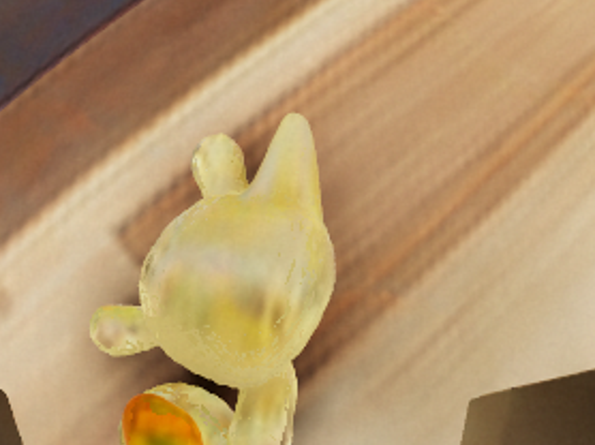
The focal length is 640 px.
Out of the spot at pixel (x=264, y=439) and the spot at pixel (x=330, y=84), which one is the farther away?
Answer: The spot at pixel (x=330, y=84).
Find the difference in distance from the camera, the spot at pixel (x=150, y=133) versus the spot at pixel (x=324, y=240). I need it in mm.
Answer: Approximately 38 mm.
camera distance: the spot at pixel (x=208, y=33) less than the yellow plush toy at pixel (x=242, y=257)? Answer yes or no.
Answer: No.
Give the depth of the spot at pixel (x=11, y=189) relative to the camera. I need it in mm.
Answer: Approximately 156 mm.
How far is the spot at pixel (x=227, y=364) from me, looking through this camera in mm?
Answer: Approximately 118 mm.
